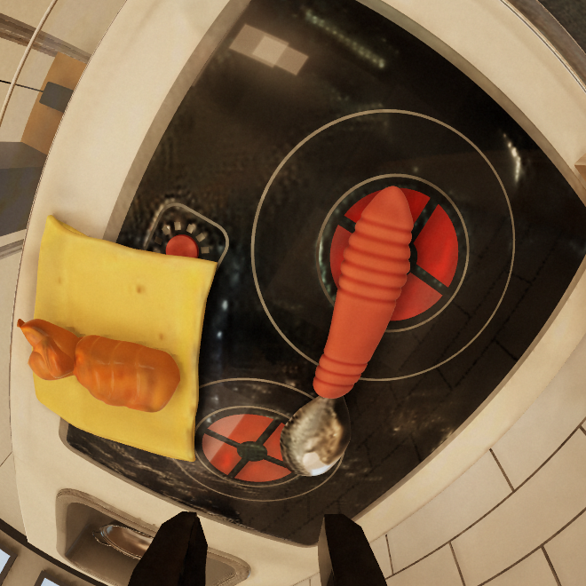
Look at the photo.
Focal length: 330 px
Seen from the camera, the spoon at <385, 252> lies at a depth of ten centimetres.
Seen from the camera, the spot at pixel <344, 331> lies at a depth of eleven centimetres.
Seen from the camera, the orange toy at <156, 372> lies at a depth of eleven centimetres.
